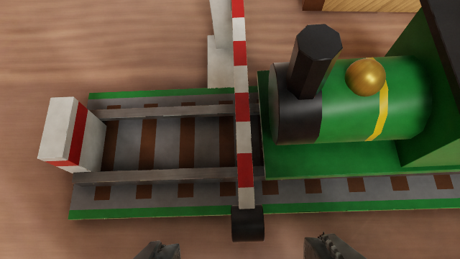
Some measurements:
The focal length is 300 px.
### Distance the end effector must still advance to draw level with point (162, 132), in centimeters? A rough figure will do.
10 centimeters

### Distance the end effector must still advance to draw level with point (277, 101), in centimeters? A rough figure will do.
4 centimeters

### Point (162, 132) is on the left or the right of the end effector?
left

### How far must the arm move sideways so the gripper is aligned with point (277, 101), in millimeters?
right: 15 millimeters

